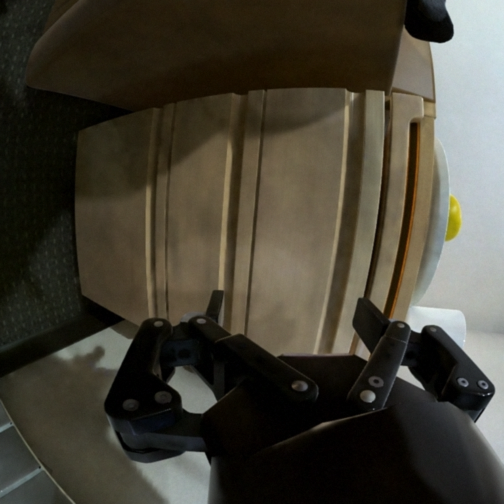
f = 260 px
to point at the spot at 269,225 how must the gripper move in left right and up down
Measure in cm.
The sideways and vertical offset from the gripper's axis to the spot at 269,225 is 0.4 cm left and 2.8 cm up.
How far must the arm move sideways so the gripper is aligned with the spot at 170,63? Measure in cm.
With respect to the gripper tips, the lateral displacement of the spot at 170,63 is 15.8 cm left.
How far forward is the spot at 347,264, measured from the fingertips along where the gripper points? Measure in cm.
For the fingertips to be even with the spot at 347,264, the arm must advance 10.7 cm.
How far does the spot at 347,264 sit to either side of the jaws? Measure in cm.
Lining my fingers up with the spot at 347,264 takes a sideways move of 8.3 cm right.
What's the along-axis gap between the gripper tips and the spot at 170,63? Measure in cm.
To be level with the spot at 170,63, the gripper must still advance 24.4 cm.
how about the spot at 170,63, up or down from the gripper's centerline in the gripper cam?
In the wrist camera frame, the gripper points at the spot at 170,63 by going up.
